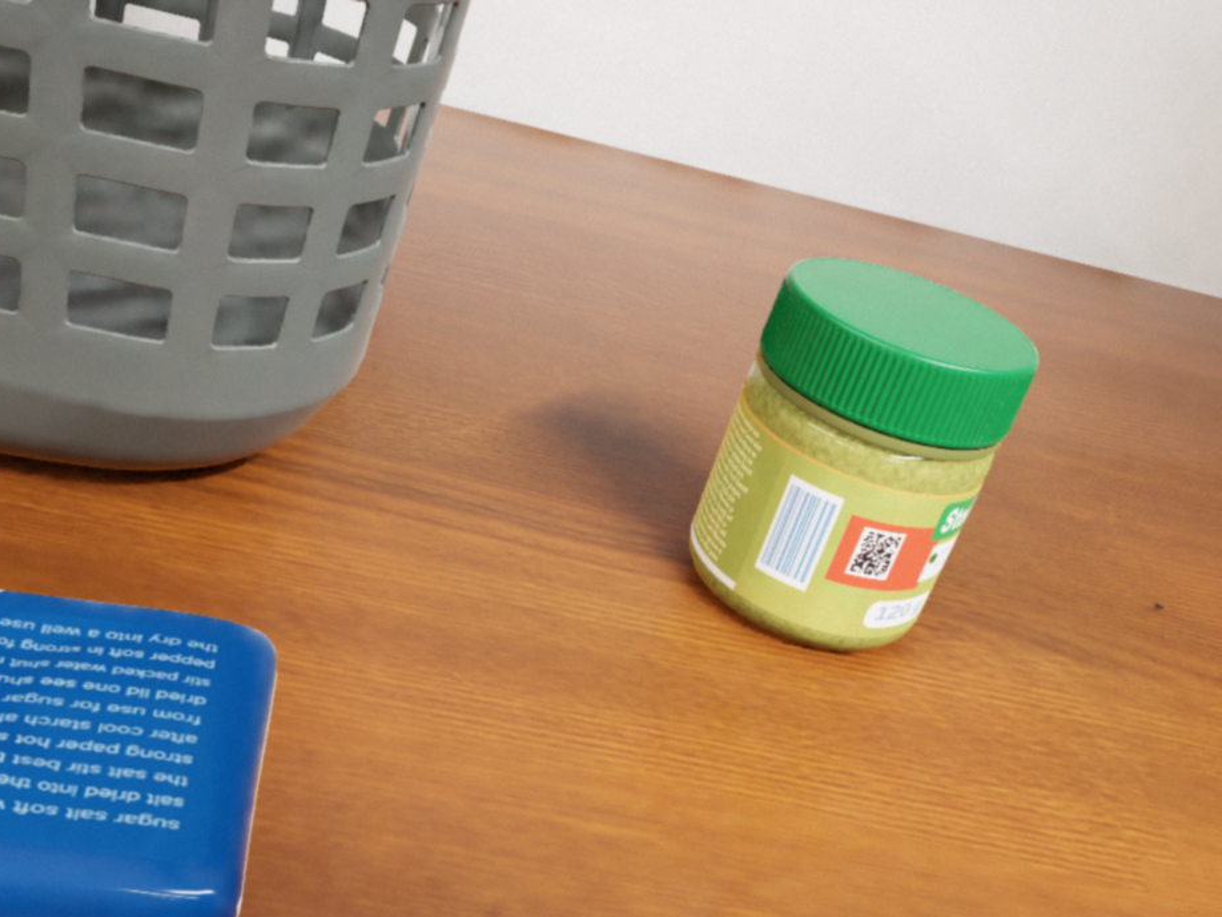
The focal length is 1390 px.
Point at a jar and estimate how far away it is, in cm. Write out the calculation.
Pixel: (872, 506)
Opposite edges: (712, 468), (946, 559)
Span in pixels = sqrt((946 - 712)**2 + (559 - 468)**2) = 251 px
Real span ~ 6.3 cm
Depth = focal length * real span / span in pixels = 1390 * 6.3 / 251 = 34.9 cm
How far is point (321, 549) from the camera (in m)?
0.342
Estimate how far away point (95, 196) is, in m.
0.426
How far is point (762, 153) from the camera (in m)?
0.740
